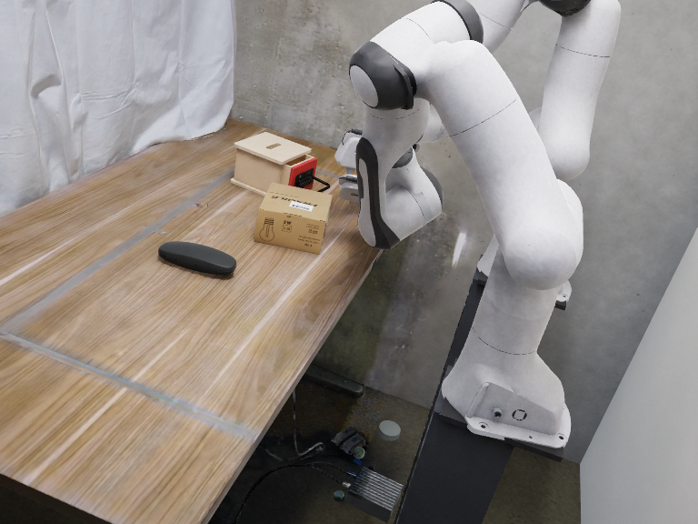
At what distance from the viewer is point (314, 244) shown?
1.466 m

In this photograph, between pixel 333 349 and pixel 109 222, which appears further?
pixel 333 349

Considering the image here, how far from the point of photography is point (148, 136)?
184.3 centimetres

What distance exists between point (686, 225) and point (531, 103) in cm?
56.5

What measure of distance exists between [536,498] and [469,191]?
40.24 inches

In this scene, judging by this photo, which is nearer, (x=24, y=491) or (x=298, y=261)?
(x=24, y=491)

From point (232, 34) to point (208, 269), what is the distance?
0.970 meters

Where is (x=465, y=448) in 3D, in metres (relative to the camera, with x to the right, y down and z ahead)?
(0.198, 0.316, 1.109)

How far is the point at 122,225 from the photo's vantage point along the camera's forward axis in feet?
4.698

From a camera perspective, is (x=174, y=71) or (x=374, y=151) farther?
(x=174, y=71)

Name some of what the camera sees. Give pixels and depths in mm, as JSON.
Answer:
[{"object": "cardboard box", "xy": [306, 220], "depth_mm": 1439}, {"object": "wooden drawer box", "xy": [265, 156], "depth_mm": 1643}, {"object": "dark grey glasses case", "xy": [215, 264], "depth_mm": 1300}]

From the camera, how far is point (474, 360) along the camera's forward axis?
1060 mm

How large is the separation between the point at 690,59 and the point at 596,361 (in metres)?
0.956

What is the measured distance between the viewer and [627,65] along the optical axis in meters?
1.754

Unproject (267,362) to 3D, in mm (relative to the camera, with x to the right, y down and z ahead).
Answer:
(-139, 172, 1121)

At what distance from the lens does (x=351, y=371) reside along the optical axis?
246.6 centimetres

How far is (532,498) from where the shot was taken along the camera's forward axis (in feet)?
6.995

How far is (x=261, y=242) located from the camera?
147.4 cm
